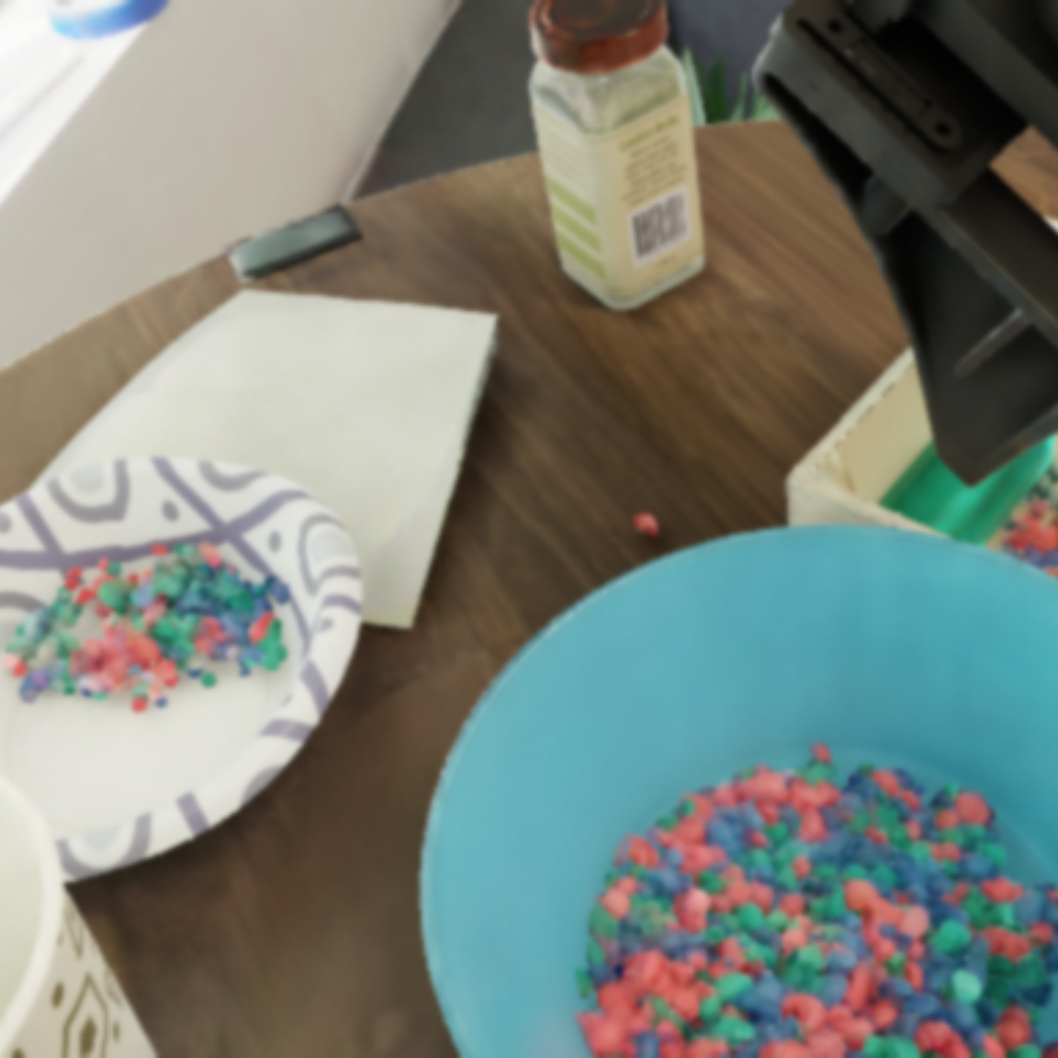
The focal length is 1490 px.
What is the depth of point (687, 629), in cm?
37.7
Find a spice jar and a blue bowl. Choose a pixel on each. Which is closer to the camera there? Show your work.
Spice jar: pixel (615, 161), depth ≈ 49.4 cm
Blue bowl: pixel (1056, 759), depth ≈ 35.9 cm
Comparison: 35.9 < 49.4
Closer to the camera: blue bowl
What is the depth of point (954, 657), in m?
0.371
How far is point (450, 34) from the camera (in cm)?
160.4
